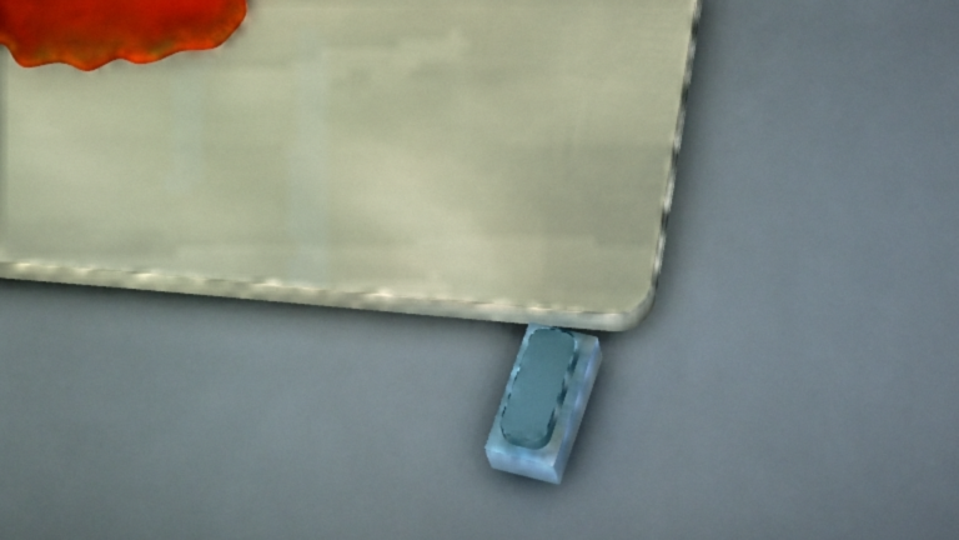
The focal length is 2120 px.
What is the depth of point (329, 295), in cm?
48.4
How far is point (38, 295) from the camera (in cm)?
50.5
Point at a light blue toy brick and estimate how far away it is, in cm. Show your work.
Position in the image: (531, 445)
Endpoints: (519, 474), (567, 330)
Size in pixels = sqrt((567 - 519)**2 + (474 - 330)**2) = 152 px
Actual size ~ 3.3 cm
Distance from the camera = focal length * actual size / size in pixels = 2120 * 3.3 / 152 = 46.0 cm
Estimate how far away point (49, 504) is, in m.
0.477
